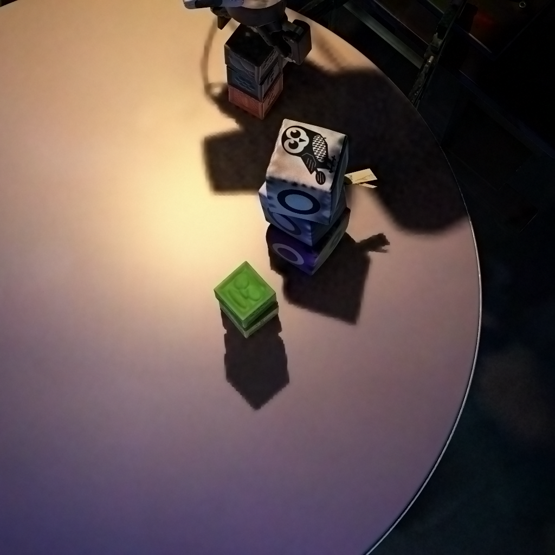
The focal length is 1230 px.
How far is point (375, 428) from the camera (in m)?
1.585
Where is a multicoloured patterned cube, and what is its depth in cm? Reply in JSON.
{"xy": [277, 240], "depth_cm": 158.9}
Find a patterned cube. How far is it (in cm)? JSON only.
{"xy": [317, 180], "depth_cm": 142.1}
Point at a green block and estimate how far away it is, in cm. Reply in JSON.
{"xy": [244, 290], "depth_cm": 146.5}
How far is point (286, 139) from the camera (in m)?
1.441
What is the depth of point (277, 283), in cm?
163.4
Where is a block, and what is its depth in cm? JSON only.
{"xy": [244, 331], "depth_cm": 151.2}
